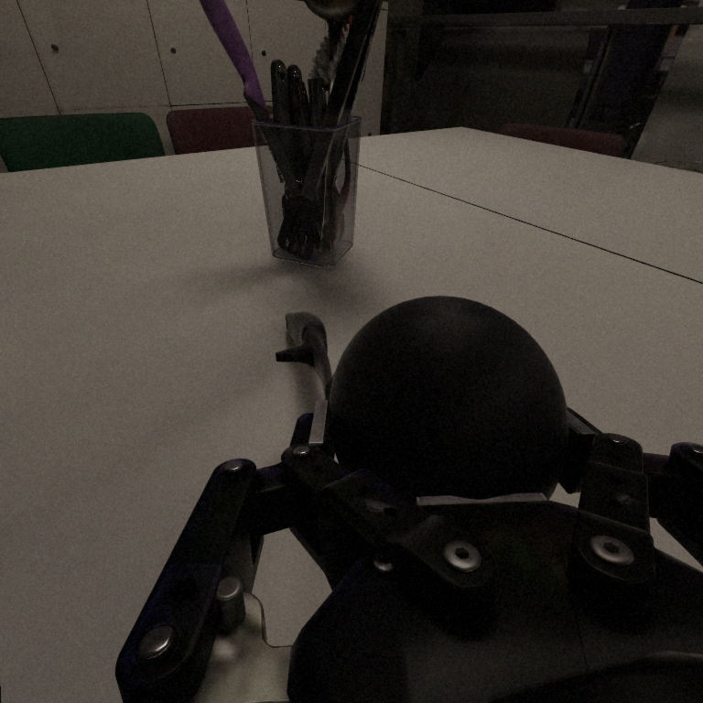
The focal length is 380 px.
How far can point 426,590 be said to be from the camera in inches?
2.55

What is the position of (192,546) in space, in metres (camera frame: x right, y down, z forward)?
(-0.033, 0.040, 0.079)

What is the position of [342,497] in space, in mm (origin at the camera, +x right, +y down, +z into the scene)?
(-2, 32, 84)

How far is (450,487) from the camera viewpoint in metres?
0.105

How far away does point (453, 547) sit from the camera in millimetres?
66

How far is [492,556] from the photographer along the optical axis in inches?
2.56

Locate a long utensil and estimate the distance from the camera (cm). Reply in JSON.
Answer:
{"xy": [348, 82], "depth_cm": 38.5}

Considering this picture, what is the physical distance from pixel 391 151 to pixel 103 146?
3.269ft

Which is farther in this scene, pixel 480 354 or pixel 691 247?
pixel 691 247

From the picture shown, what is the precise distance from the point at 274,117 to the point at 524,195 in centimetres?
57.1

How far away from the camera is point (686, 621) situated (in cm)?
6.1

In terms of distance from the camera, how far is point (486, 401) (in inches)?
4.08

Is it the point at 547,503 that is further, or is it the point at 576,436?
the point at 576,436

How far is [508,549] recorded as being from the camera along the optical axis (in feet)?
0.251

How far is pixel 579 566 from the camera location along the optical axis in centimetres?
6.4

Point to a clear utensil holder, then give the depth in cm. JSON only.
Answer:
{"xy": [313, 160], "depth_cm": 42.4}

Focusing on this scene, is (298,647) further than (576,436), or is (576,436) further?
(576,436)

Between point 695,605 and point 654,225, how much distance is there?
828 millimetres

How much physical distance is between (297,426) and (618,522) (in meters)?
0.098
